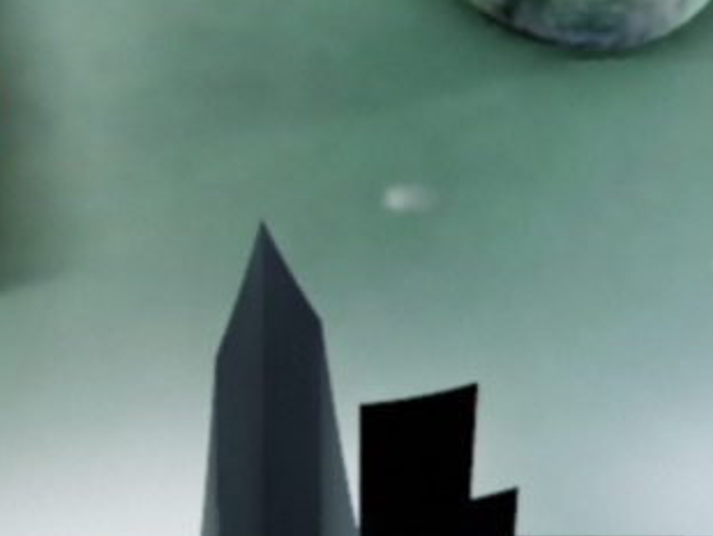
- How far away does the spot at (490, 532) sit from the point where this was shot?
- 1.8 cm
- What's the distance from my viewpoint to the spot at (287, 361)?
- 1.8 cm
- camera to the spot at (291, 343) distance pls
- 1.8 cm
